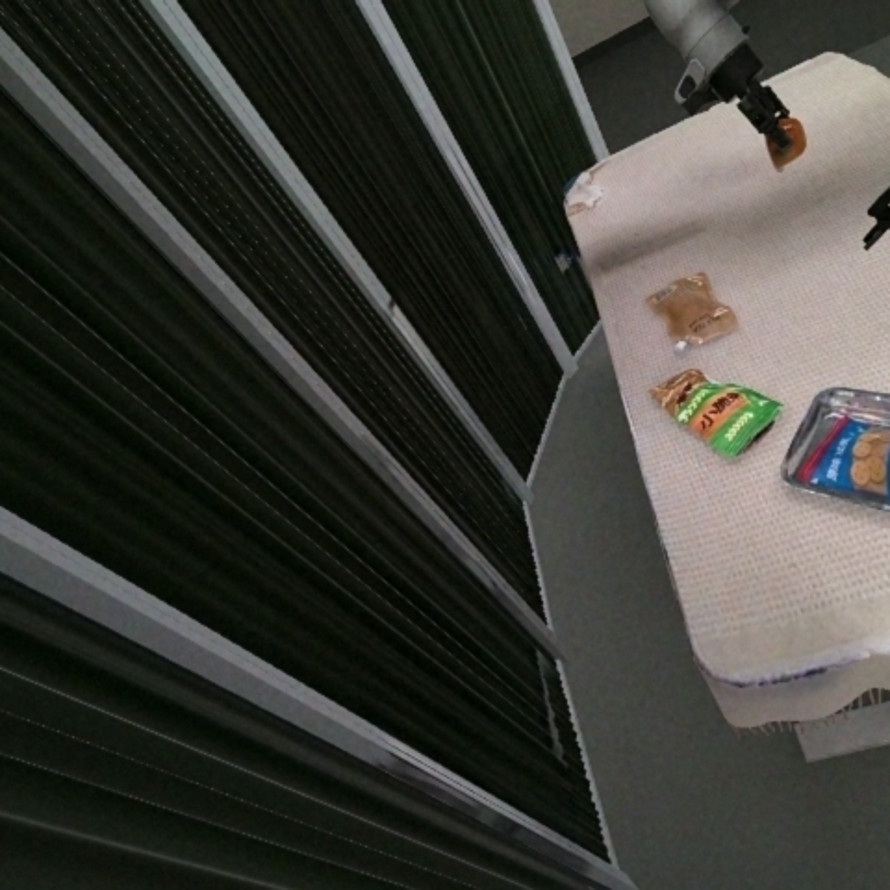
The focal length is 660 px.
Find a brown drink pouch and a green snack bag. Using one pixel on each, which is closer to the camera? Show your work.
Brown drink pouch: at (685, 323), depth ≈ 114.2 cm
Green snack bag: at (701, 406), depth ≈ 99.5 cm
Compare the depths: 99.5 < 114.2
Answer: green snack bag
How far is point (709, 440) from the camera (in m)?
0.964
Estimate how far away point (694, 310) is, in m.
1.145
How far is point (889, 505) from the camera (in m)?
0.798
